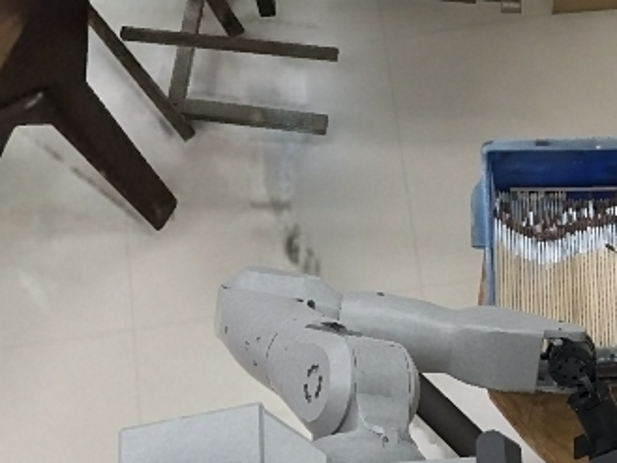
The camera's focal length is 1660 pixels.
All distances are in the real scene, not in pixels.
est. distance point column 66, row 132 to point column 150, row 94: 0.3 metres
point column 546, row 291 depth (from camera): 2.5 metres
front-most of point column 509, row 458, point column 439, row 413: point column 509, row 458
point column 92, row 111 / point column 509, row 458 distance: 1.9 metres
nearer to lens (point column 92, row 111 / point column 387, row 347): point column 387, row 347
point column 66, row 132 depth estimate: 3.4 metres
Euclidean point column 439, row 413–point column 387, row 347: 1.4 metres
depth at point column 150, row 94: 3.6 metres
